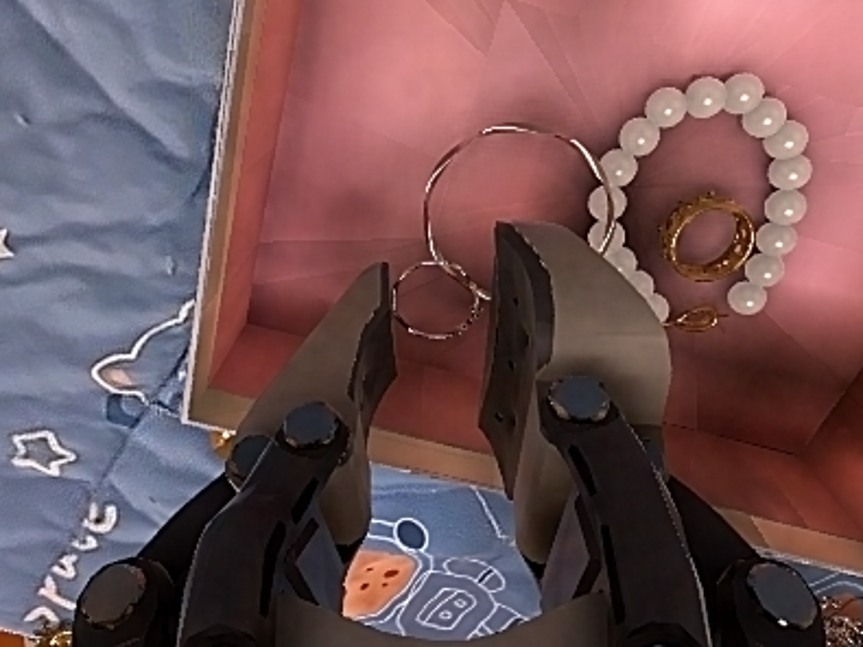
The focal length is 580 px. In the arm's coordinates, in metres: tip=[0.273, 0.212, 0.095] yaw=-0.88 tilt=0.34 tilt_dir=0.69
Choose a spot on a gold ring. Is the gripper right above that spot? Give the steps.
Gold ring: at (691, 210)
Where the gripper would land: (436, 216)
Gap right in the image ~ 0.069 m
Gap up in the image ~ 0.003 m
Image right, in the arm's axes = (cos(yaw), sin(yaw)) = (cos(-0.88), sin(-0.88)) = (0.637, -0.771)
Image up, in the arm's axes = (-sin(yaw), cos(yaw)) = (0.771, 0.637)
Move = gap right * image right + gap up * image up = 0.069 * (0.637, -0.771) + 0.003 * (0.771, 0.637) = (0.046, -0.051) m
Goal = tip + move = (0.273, 0.212) + (0.046, -0.051) = (0.319, 0.161) m
Distance to move = sqrt(0.046**2 + (-0.051)**2) = 0.069 m
Lined up (within 0.02 m)? 0.069 >= 0.02, so no
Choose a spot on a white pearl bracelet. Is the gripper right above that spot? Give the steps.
White pearl bracelet: at (772, 119)
Where the gripper would land: (436, 216)
Gap right in the image ~ 0.086 m
Gap up in the image ~ 0.027 m
Image right, in the arm's axes = (cos(yaw), sin(yaw)) = (cos(-0.88), sin(-0.88)) = (0.637, -0.771)
Image up, in the arm's axes = (-sin(yaw), cos(yaw)) = (0.771, 0.637)
Move = gap right * image right + gap up * image up = 0.086 * (0.637, -0.771) + 0.027 * (0.771, 0.637) = (0.076, -0.049) m
Goal = tip + move = (0.273, 0.212) + (0.076, -0.049) = (0.349, 0.163) m
Distance to move = sqrt(0.076**2 + (-0.049)**2) = 0.090 m
Lined up (within 0.02 m)? 0.090 >= 0.02, so no
